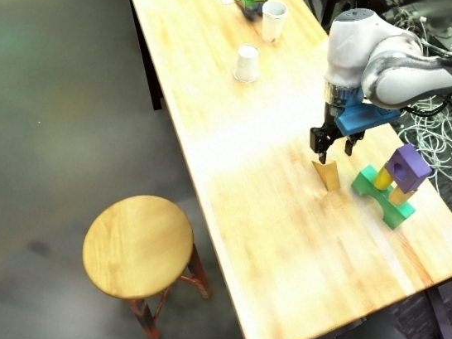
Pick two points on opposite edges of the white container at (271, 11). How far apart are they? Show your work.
True size ~ 6.4 cm
Edges: (263, 22), (283, 22)
Size in the image = 283 - 263 = 20 px
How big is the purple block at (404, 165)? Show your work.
True size ~ 8.8 cm
Edges: (394, 151), (420, 185)
Size in the image = sqrt((420 - 394)**2 + (185 - 151)**2) = 43 px
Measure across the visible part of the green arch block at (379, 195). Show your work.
True size ~ 14.9 cm
Edges: (358, 174), (404, 220)
Size in the image = sqrt((404 - 358)**2 + (220 - 174)**2) = 65 px
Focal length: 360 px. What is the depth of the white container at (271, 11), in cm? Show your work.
Depth = focal length * true size / size in the image = 360 * 6.4 / 20 = 115.2 cm
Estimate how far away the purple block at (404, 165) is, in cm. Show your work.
Depth = focal length * true size / size in the image = 360 * 8.8 / 43 = 73.7 cm
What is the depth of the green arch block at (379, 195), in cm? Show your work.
Depth = focal length * true size / size in the image = 360 * 14.9 / 65 = 82.5 cm
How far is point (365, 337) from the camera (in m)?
1.167
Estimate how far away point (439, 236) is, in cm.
89.2
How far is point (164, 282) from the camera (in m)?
1.058
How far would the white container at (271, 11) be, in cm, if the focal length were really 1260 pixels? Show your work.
Depth = focal length * true size / size in the image = 1260 * 6.4 / 20 = 403.2 cm
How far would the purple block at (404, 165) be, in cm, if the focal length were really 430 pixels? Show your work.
Depth = focal length * true size / size in the image = 430 * 8.8 / 43 = 88.0 cm
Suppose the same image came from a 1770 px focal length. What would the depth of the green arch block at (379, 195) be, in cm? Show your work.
Depth = focal length * true size / size in the image = 1770 * 14.9 / 65 = 405.7 cm
